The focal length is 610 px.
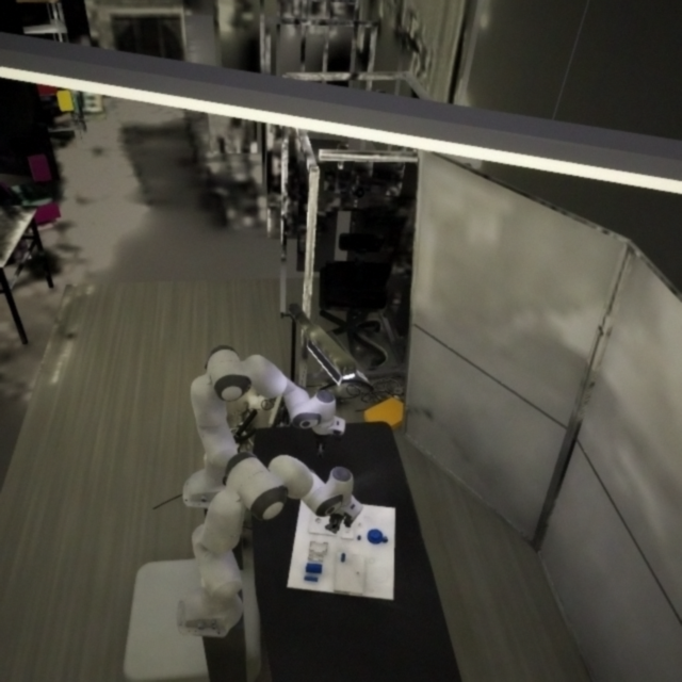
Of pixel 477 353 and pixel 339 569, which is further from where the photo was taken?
pixel 477 353

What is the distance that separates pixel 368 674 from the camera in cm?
199.7

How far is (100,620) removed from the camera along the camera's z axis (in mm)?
2795

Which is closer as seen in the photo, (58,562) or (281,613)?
(281,613)

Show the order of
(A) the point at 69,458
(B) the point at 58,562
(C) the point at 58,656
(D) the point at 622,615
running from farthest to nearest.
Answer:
(A) the point at 69,458
(B) the point at 58,562
(C) the point at 58,656
(D) the point at 622,615

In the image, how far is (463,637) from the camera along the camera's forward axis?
285.6cm

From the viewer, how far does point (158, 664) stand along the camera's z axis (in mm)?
2457

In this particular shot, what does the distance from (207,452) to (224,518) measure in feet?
1.732

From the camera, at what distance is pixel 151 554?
305.8cm

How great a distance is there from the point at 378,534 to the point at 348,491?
0.358 meters

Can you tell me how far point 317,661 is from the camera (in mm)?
2016

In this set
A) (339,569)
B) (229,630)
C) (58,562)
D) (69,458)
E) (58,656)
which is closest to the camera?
(229,630)

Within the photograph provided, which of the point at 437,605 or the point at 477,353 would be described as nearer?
the point at 437,605

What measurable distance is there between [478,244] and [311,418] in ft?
3.259

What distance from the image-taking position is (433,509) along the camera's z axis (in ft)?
11.084

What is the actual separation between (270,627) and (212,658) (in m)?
0.294

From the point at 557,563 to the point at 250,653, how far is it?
151.6 centimetres

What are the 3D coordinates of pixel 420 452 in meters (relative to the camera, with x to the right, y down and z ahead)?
(0.479, 0.672, 3.682)

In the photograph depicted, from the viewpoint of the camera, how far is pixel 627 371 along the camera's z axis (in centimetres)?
210.2

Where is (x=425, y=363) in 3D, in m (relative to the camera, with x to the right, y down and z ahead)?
(0.450, 0.122, 3.241)

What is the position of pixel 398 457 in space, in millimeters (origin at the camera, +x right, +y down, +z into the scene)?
(251, 514, 2686)

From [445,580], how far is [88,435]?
7.156 ft

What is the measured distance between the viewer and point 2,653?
8.724 ft
